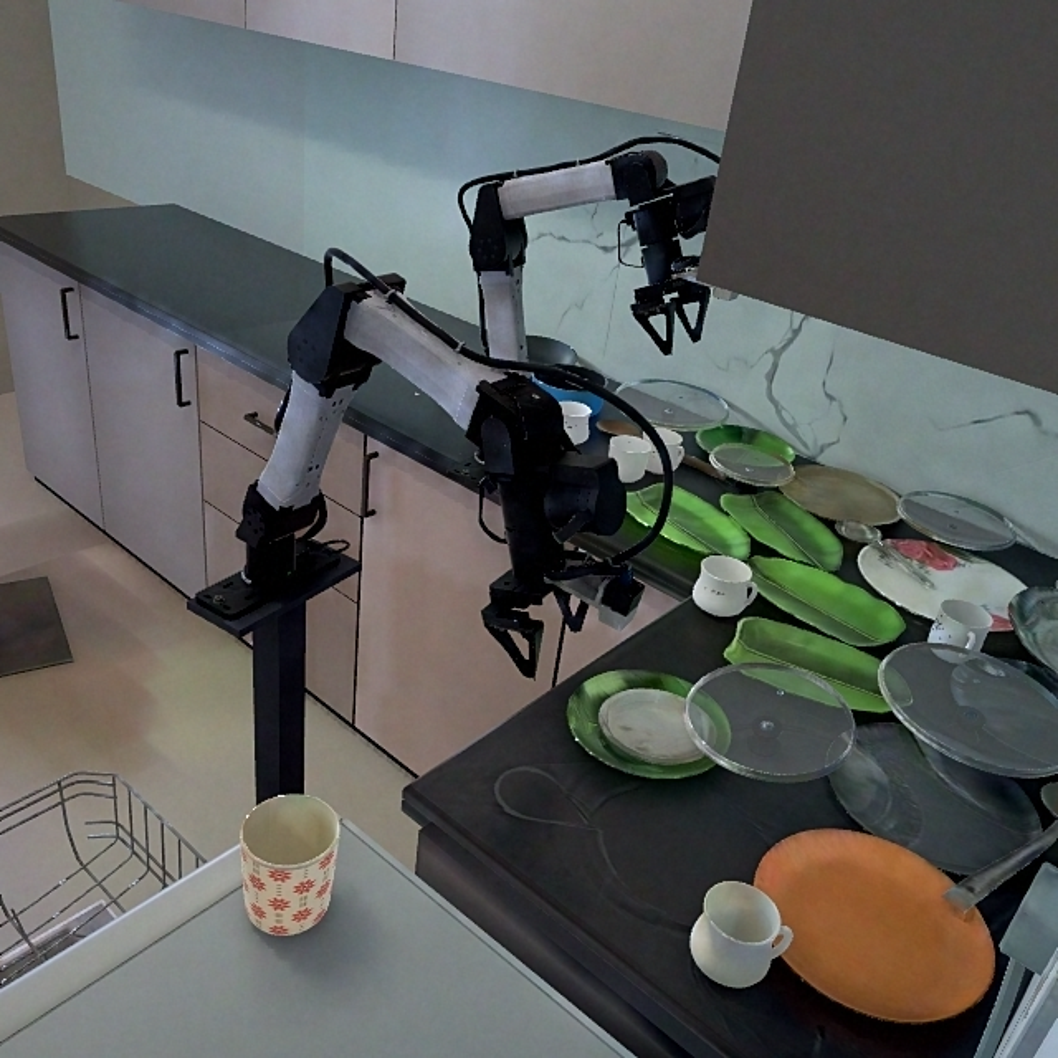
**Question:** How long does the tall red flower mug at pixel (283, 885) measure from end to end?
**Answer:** roughly 11.5cm

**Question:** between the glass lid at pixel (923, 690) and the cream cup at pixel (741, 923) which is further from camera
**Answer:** the glass lid

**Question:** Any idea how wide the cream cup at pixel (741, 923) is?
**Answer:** roughly 7.3cm

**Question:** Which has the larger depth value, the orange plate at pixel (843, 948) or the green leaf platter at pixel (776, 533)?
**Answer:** the green leaf platter

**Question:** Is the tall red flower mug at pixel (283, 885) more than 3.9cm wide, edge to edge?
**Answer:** yes

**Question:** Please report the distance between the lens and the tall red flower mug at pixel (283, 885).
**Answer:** roughly 79.8cm

